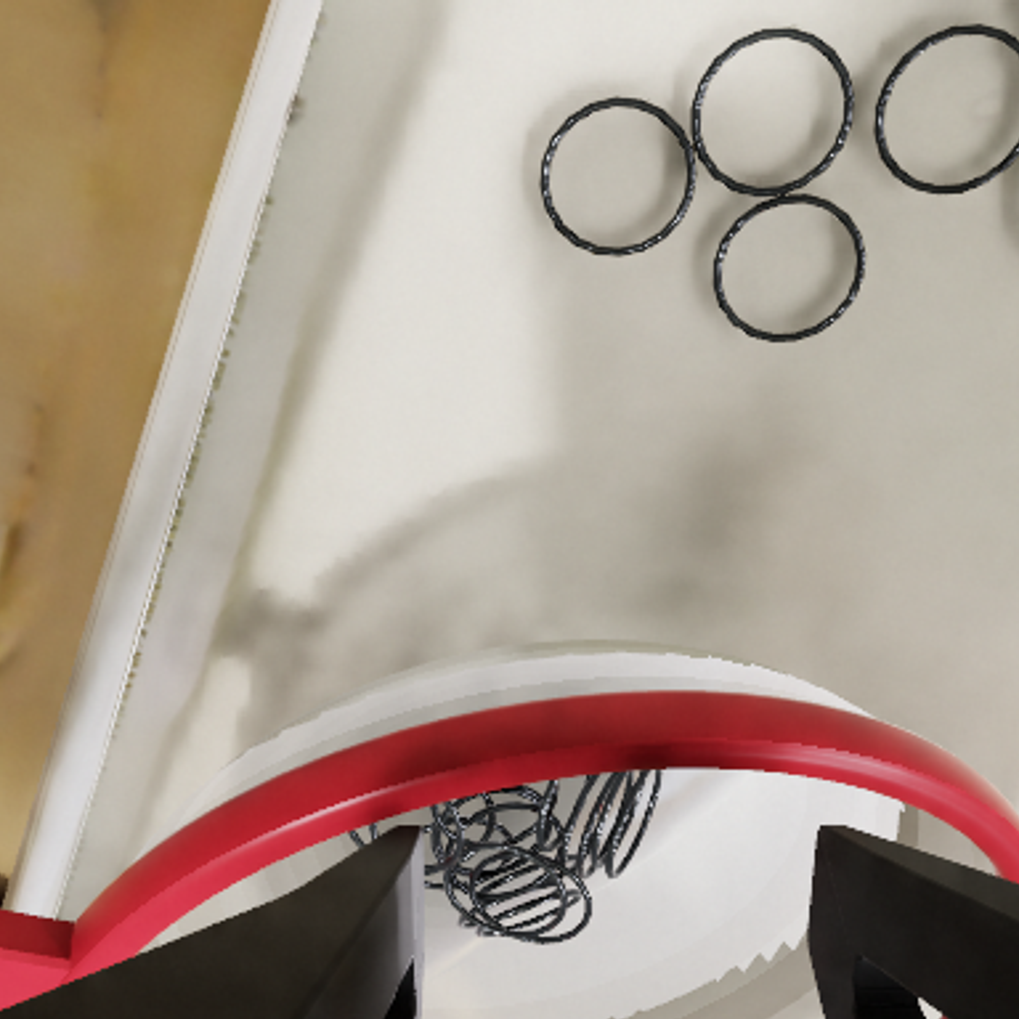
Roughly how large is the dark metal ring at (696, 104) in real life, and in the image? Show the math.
Physical span ≈ 1.9 cm
Edges: (772, 29), (772, 195)
Span in pixels = 195 − 29 = 166 px
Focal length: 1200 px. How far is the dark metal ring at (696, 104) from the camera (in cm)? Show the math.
Distance = focal length × physical span / span in pixels = 1200 × 1.9 / 166 = 13.7 cm
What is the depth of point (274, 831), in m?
0.12
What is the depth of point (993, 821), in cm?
13.5
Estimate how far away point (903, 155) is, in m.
0.14
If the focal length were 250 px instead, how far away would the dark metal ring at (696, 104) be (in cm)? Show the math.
Distance = focal length × physical span / span in pixels = 250 × 1.9 / 166 = 2.9 cm
